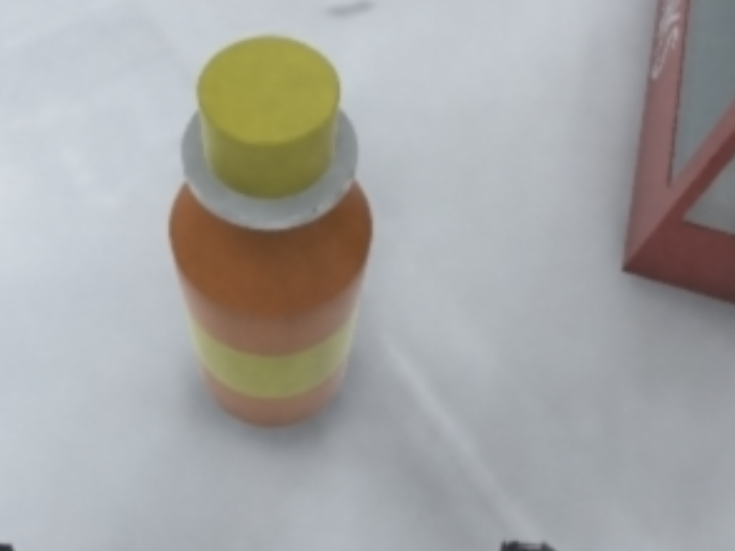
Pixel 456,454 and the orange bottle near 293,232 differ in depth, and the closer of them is the orange bottle near 293,232.
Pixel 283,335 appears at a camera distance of 15.0 centimeters.
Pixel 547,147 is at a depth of 25.8 centimeters.
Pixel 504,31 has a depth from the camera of 28.1 centimeters.
